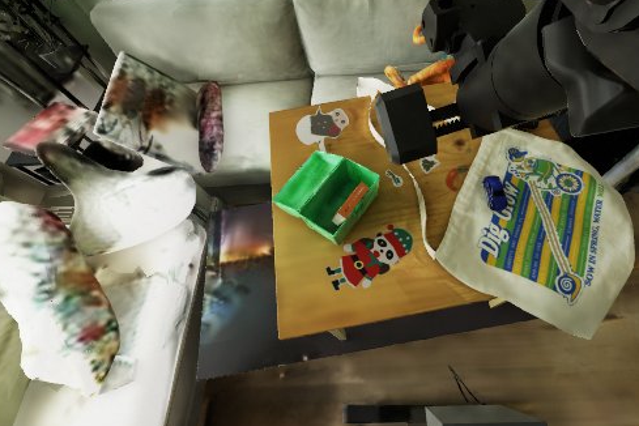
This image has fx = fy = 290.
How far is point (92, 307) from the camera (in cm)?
92.4
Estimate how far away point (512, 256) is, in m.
0.490
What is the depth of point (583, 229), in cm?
50.5
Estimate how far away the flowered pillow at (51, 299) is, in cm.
91.4
